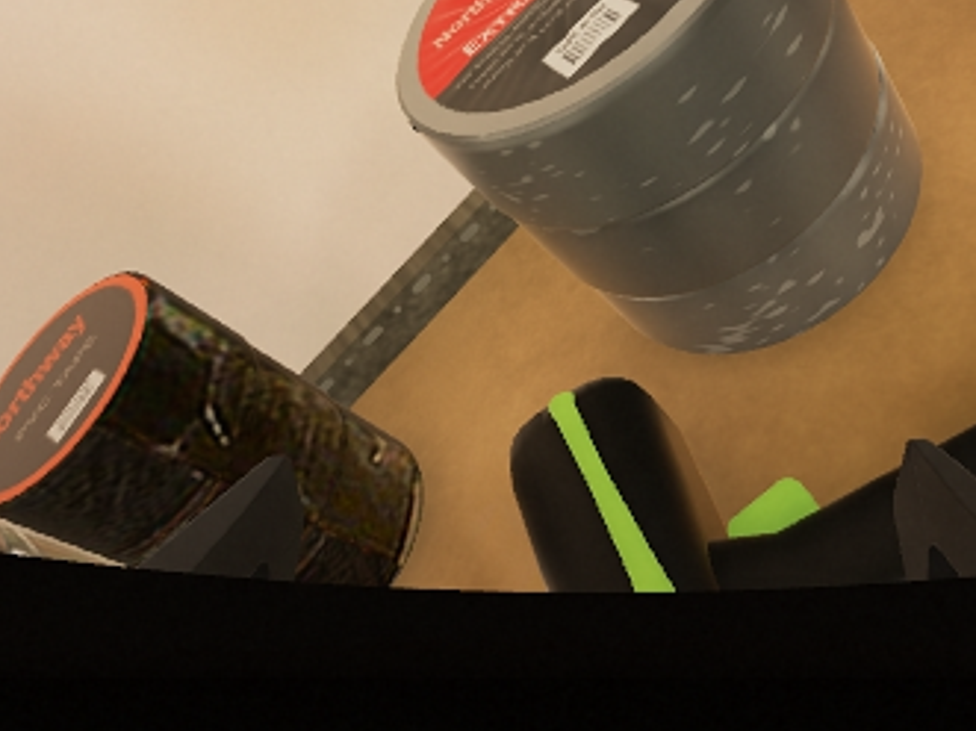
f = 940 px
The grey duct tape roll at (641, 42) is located 15.6 cm from the end effector's fingertips.
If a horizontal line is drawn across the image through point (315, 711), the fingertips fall above it.
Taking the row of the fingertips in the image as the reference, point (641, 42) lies above it.
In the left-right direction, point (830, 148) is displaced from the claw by 7.7 cm right.
